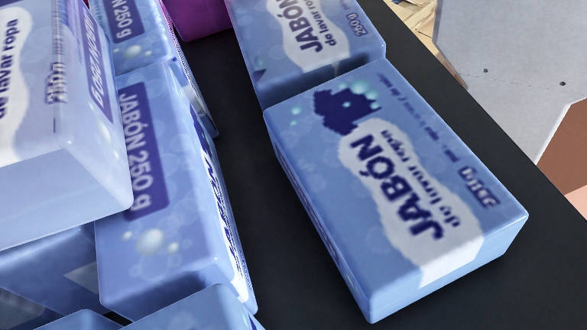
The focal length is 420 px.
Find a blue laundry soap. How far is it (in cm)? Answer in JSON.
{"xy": [378, 220], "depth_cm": 15.2}
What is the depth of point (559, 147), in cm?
194.1
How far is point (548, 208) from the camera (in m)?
0.183
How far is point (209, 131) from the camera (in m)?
0.226
